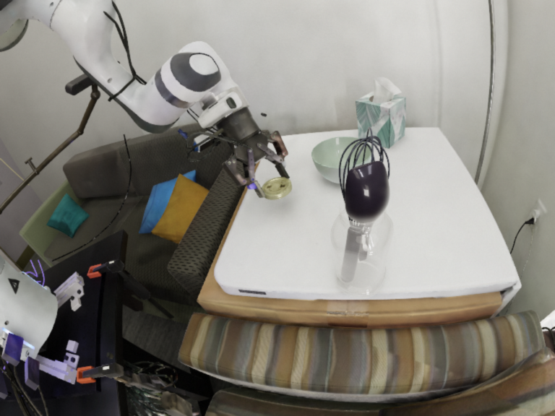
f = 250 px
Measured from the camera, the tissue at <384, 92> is 61.6 centimeters away.
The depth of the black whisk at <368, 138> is 24.3 centimeters.
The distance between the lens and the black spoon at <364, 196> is 24.4 centimeters.
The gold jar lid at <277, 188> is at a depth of 52.6 centimeters.
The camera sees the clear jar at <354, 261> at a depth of 31.2 centimeters.
